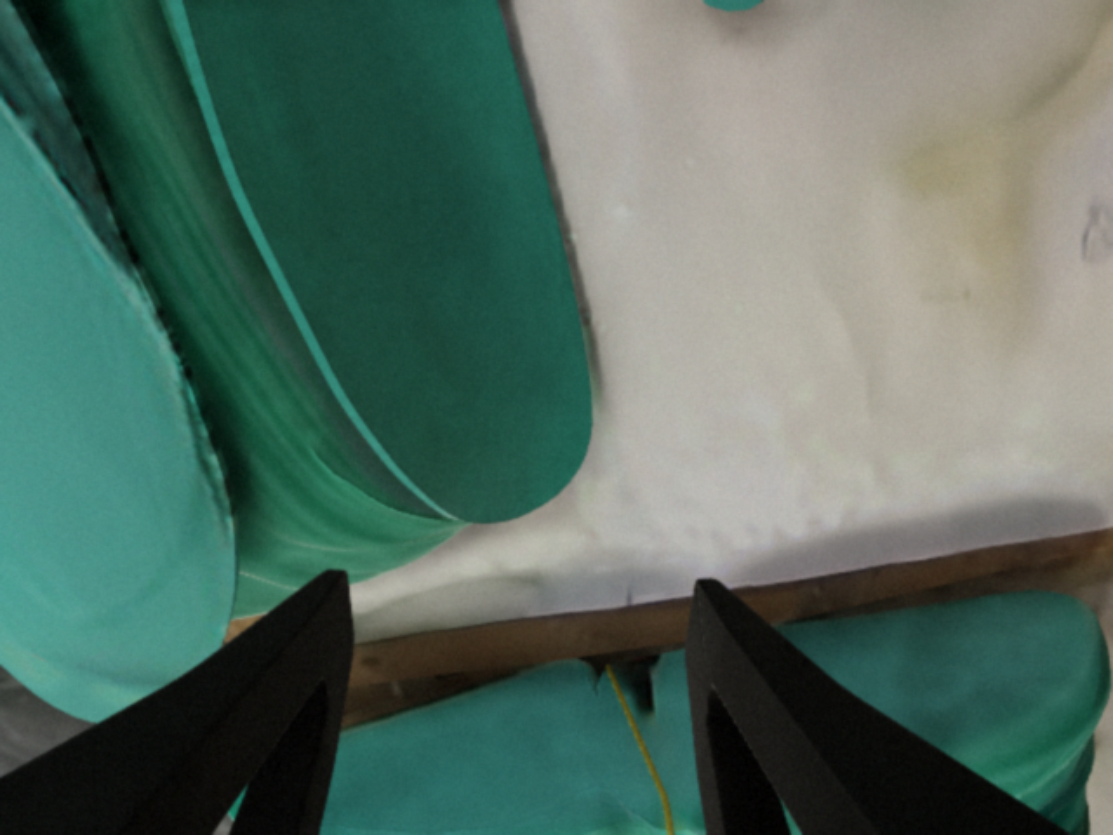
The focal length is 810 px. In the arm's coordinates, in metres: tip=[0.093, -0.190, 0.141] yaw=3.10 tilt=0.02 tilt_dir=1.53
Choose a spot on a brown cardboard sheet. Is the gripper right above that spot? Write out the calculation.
Brown cardboard sheet: pixel (613, 627)
Where the gripper would land: (529, 373)
Gap right in the picture ≈ 0.027 m
Gap up in the picture ≈ -0.091 m
Picture right, in the arm's axes = (cos(yaw), sin(yaw)) = (cos(3.10), sin(3.10)) = (-0.999, 0.042)
Picture up, in the arm's axes = (-sin(yaw), cos(yaw)) = (-0.042, -0.999)
Move = gap right × picture right + gap up × picture up = 0.027 × (-0.999, 0.042) + (-0.091) × (-0.042, -0.999) = (-0.023, 0.092) m
Goal = tip + move = (0.093, -0.190) + (-0.023, 0.092) = (0.070, -0.098) m
Distance to move = √((-0.023)² + 0.092²) = 0.095 m
Lined up (within 0.02 m)? 0.095 ≥ 0.02, so no
